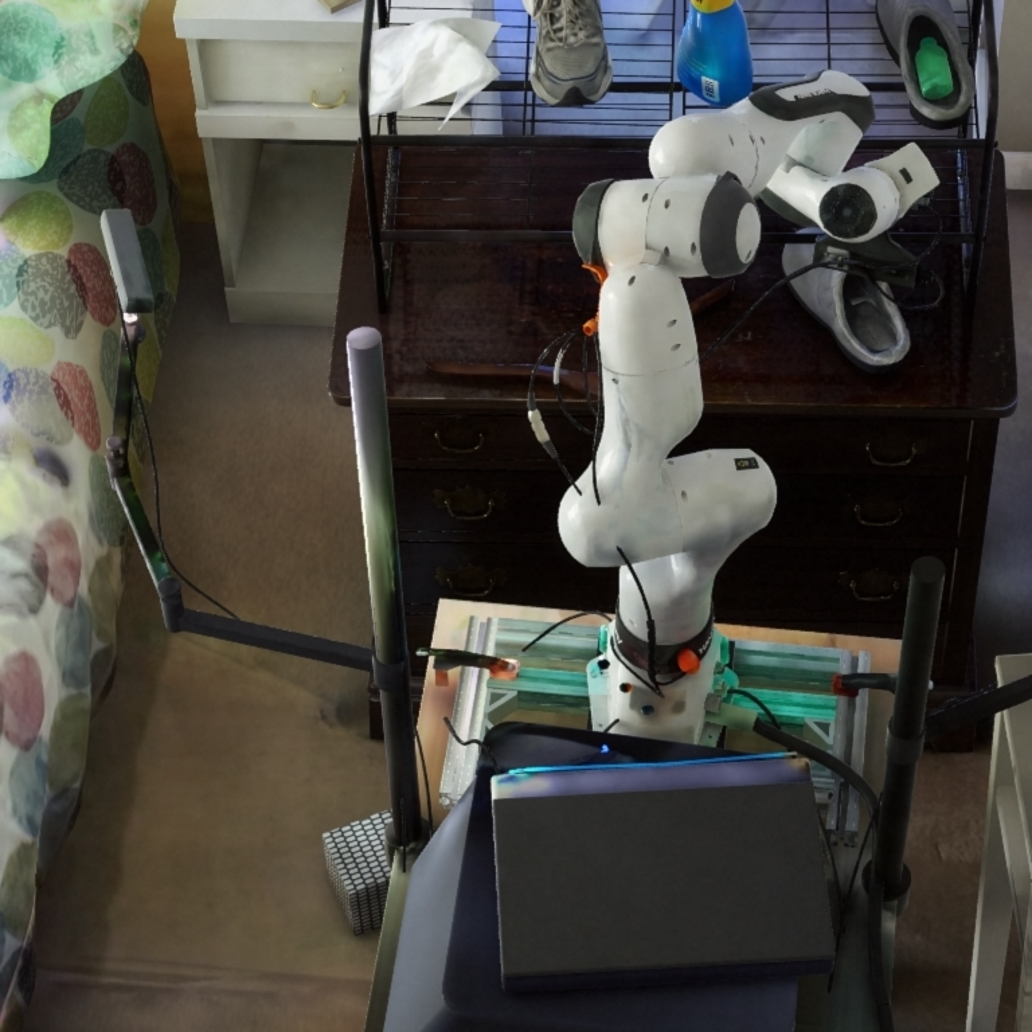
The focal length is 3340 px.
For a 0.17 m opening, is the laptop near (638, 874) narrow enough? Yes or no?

No.

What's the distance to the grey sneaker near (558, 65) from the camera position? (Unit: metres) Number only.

4.29

